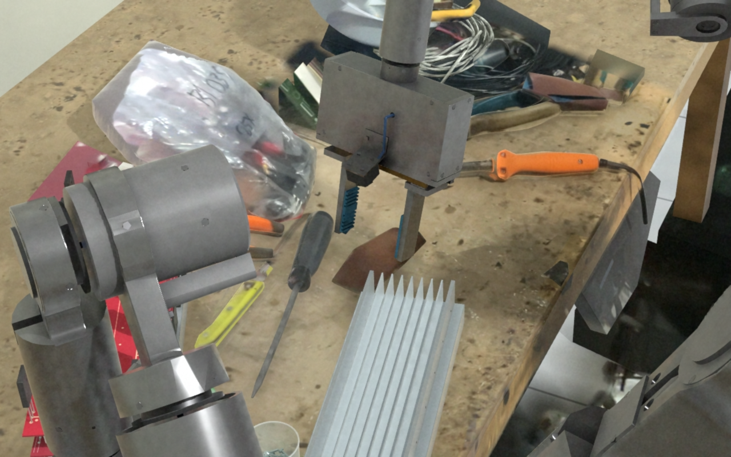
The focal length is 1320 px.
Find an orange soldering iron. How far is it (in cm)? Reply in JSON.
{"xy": [513, 167], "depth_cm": 141.7}
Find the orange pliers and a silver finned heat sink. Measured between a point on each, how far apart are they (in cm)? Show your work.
Orange pliers: pixel (263, 227), depth ~ 136.4 cm
Silver finned heat sink: pixel (404, 369), depth ~ 117.7 cm
Difference in the image plane ~ 18.9 cm
Depth difference = 136.4 - 117.7 = 18.7 cm
Straight-line distance = sqrt(difference in the image plane**2 + depth difference**2) = sqrt(18.9**2 + 18.7**2) = 26.6 cm
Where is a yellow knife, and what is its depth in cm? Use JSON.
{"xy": [239, 299], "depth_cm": 128.0}
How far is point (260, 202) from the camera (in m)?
1.373
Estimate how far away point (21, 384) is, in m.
1.009
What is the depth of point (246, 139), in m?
1.413
